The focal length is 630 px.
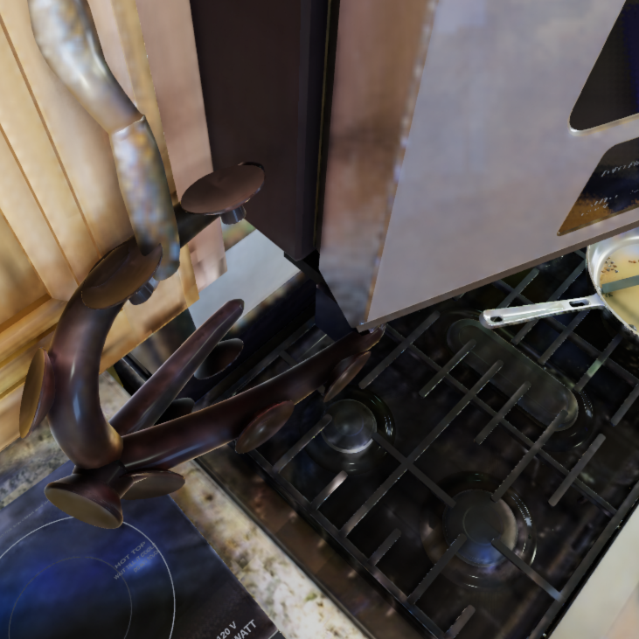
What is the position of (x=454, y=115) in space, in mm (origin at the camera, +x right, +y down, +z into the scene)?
(36, -54, 168)

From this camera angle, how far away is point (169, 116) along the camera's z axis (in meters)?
0.240

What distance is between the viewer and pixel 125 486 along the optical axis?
0.230 metres

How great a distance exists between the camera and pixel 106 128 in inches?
6.50

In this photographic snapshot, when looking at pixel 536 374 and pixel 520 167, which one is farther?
pixel 536 374

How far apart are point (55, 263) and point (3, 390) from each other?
5.2cm

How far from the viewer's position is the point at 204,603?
0.636 m

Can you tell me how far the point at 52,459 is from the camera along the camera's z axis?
2.525 ft

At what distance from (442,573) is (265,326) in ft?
1.229

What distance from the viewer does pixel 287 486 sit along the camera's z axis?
29.52 inches

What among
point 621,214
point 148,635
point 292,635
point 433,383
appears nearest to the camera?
point 621,214

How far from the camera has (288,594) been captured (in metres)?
0.701

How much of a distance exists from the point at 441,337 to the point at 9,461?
22.84 inches

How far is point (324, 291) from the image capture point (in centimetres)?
28.2

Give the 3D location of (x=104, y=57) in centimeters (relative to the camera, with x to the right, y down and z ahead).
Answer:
(-5.6, -6.8, 16.7)

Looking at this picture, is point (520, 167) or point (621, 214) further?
point (621, 214)

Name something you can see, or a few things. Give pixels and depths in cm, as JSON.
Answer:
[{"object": "dark branching rack", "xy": [95, 492], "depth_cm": 21.6}]

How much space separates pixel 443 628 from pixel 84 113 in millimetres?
700
